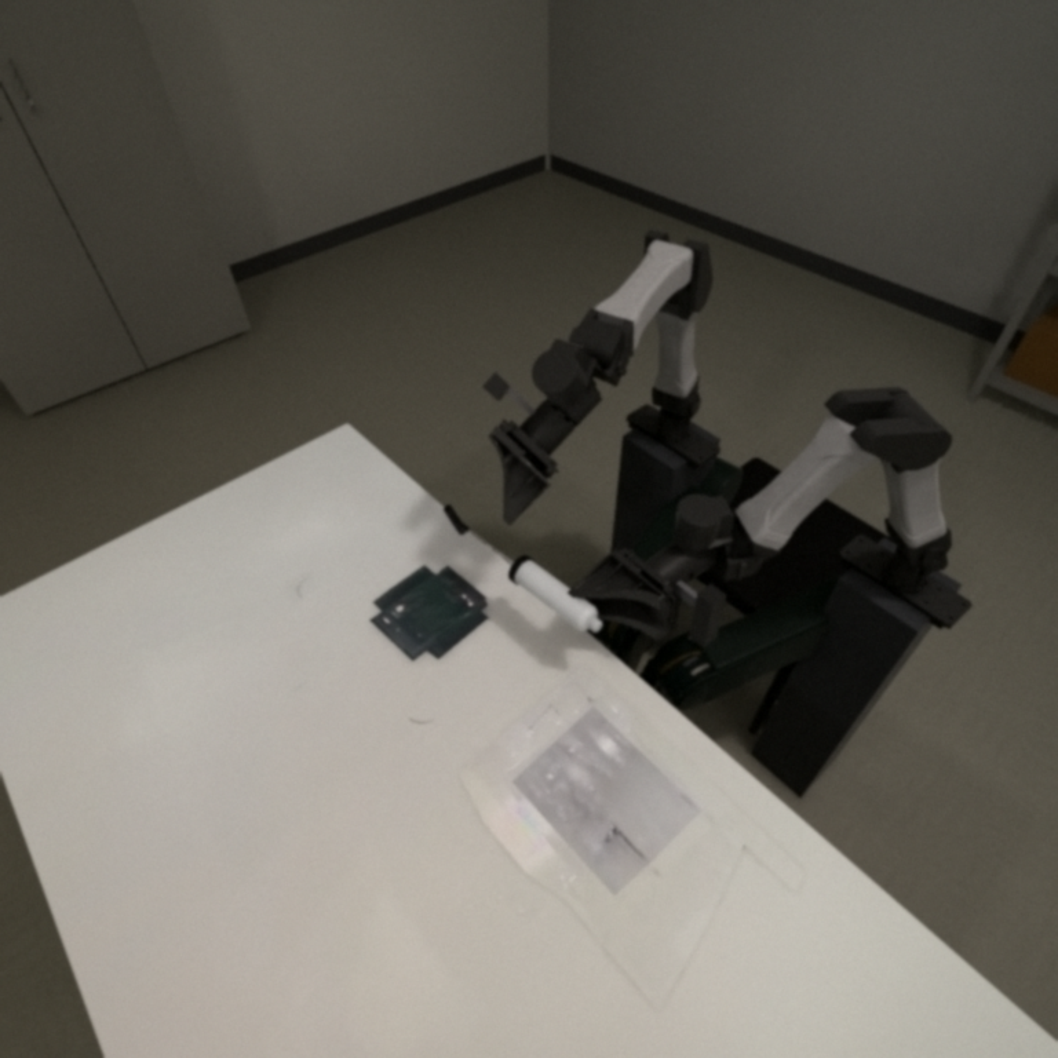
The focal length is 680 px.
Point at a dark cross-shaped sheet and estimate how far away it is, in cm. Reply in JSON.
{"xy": [449, 601], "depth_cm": 103.0}
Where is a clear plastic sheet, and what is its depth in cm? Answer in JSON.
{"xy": [573, 781], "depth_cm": 84.0}
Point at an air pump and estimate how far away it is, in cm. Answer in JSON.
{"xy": [559, 605], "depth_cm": 88.2}
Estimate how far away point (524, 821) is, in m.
0.809
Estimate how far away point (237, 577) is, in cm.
107.4
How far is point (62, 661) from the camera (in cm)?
97.6
